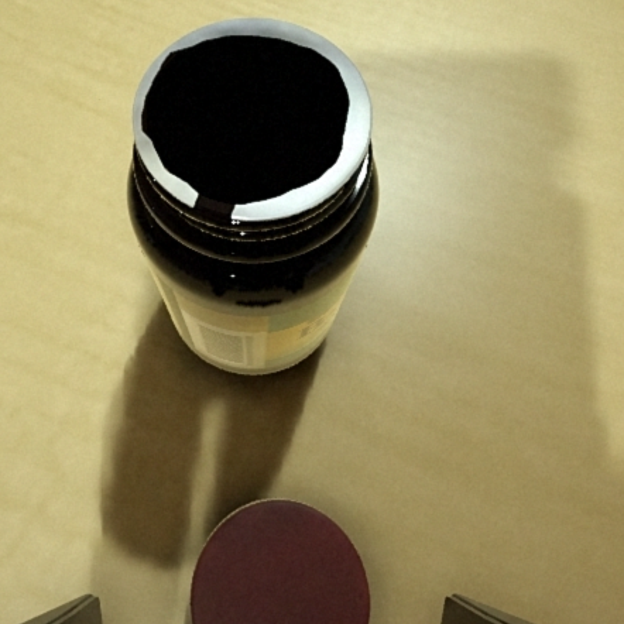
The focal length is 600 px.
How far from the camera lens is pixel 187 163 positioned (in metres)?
0.129

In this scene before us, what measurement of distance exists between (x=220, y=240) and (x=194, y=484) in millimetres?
86

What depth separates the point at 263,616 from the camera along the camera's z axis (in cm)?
13.8

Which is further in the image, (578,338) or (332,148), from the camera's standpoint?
(578,338)

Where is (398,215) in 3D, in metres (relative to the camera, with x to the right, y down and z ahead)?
(0.026, -0.030, 0.182)

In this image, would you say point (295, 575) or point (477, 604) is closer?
point (477, 604)

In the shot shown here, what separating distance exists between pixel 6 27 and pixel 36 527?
0.528 feet

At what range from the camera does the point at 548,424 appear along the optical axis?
0.553ft

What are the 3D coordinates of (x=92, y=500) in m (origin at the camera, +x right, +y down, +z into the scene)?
(-0.056, 0.047, 0.152)

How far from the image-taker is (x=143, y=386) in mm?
161

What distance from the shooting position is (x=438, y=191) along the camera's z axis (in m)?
0.186

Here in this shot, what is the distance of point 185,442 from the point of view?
0.518ft

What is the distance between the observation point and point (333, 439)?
162mm

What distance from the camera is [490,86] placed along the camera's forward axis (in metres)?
0.199

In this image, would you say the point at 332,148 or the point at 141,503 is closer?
the point at 332,148

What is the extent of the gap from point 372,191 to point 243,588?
0.092m

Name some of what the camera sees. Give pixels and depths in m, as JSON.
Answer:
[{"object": "dark brown bottle", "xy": [249, 268], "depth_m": 0.098}]

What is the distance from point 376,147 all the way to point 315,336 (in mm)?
75
